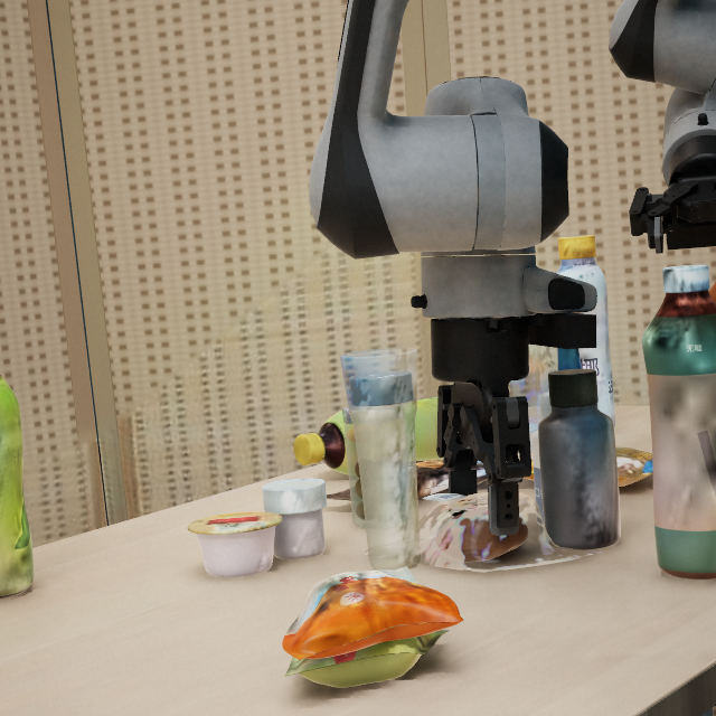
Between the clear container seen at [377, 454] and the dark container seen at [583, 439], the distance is 0.16 meters.
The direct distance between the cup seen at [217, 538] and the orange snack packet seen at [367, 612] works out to 0.33 meters.
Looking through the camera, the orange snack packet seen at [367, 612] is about 0.95 meters away.
